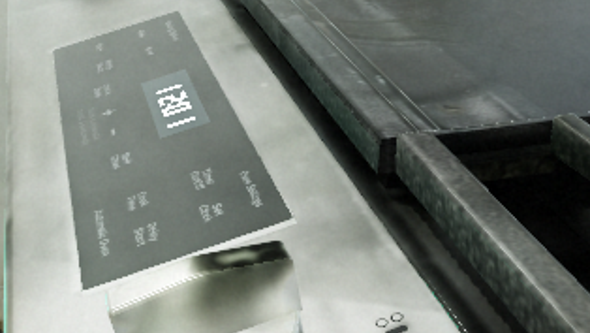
(1) Is it the black stovetop grate at (525, 286) or the spot at pixel (574, 243) that's closer to the camera?
Solution: black stovetop grate at (525, 286)
(2) As seen in the photo, which lies farther from the camera: the spot at pixel (260, 83) or the spot at pixel (198, 283)?
Solution: spot at pixel (260, 83)
(3) Please report the distance between the lens and the spot at pixel (123, 187). (in millimeters) Leave out the unit.
Solution: 344
(4) Depth of the spot at pixel (186, 324) from the viewer? (in millimeters) Leave out the unit.
Solution: 222
(5) Does the camera see the spot at pixel (579, 15) from a shorter distance than the spot at pixel (583, 234)? Reply YES or NO.
Solution: NO
(6) Estimate how far the spot at pixel (574, 243) lies from the black stovetop grate at (525, 286) in the physical scene. (in millimeters) Leave out the unit.
Solution: 125
(7) What's the straight distance from the spot at pixel (579, 15) over to the spot at pixel (198, 283)? (in millimeters) Leave out the unit.
Solution: 310
